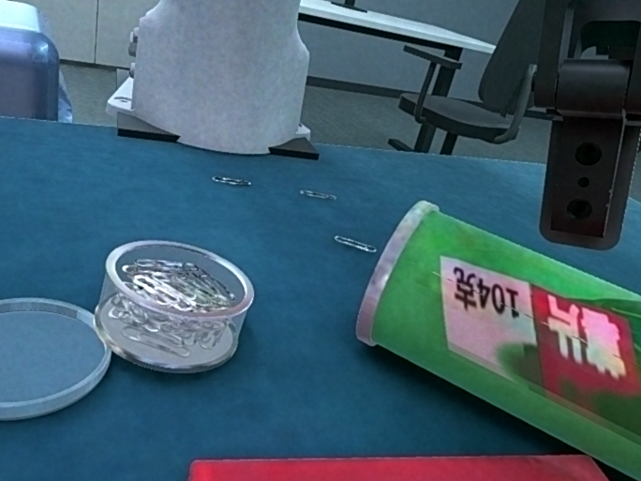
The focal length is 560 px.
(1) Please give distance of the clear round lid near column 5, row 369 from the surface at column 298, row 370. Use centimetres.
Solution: about 11.1cm
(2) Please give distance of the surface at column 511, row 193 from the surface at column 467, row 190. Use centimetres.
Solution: about 5.7cm
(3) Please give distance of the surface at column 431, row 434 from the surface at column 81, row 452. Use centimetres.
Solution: about 12.9cm
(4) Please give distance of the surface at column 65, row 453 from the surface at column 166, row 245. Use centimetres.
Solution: about 9.7cm
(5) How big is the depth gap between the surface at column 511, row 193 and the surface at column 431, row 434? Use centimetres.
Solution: about 33.1cm
